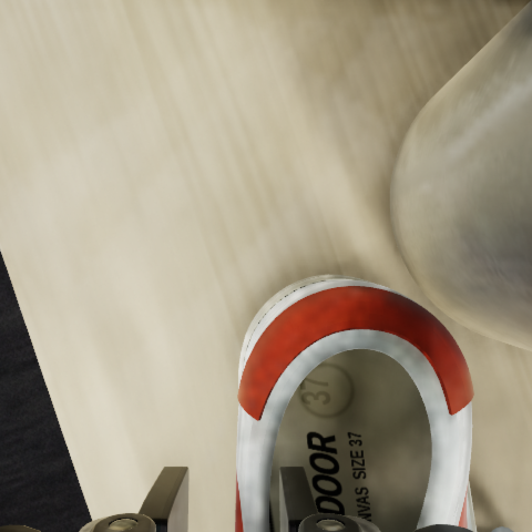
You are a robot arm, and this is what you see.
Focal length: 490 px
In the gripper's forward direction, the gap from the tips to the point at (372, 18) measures 2.2 cm.
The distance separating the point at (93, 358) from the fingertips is 7.2 cm.
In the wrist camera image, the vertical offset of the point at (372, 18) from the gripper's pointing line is 15.4 cm up.
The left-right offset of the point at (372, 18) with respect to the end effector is 4.7 cm to the right.
